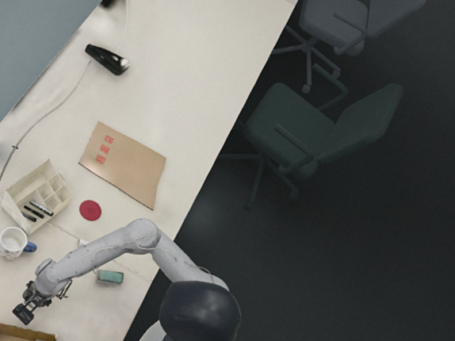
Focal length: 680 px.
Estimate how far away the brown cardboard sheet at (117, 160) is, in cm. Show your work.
Physical span ≈ 34.1 cm
Edges: (87, 144), (158, 183)
Apparent span = √((158 - 87)² + (183 - 144)²) = 81 px
Distance from the camera = focal length × physical span / apparent span = 680 × 34.1 / 81 = 286.3 cm
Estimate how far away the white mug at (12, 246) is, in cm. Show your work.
Physical span ≈ 11.2 cm
Edges: (3, 257), (25, 234)
Apparent span = √((25 - 3)² + (257 - 234)²) = 32 px
Distance from the camera = focal length × physical span / apparent span = 680 × 11.2 / 32 = 238.0 cm
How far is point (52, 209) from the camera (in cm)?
257.4
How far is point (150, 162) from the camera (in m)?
2.931
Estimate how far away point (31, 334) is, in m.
2.339
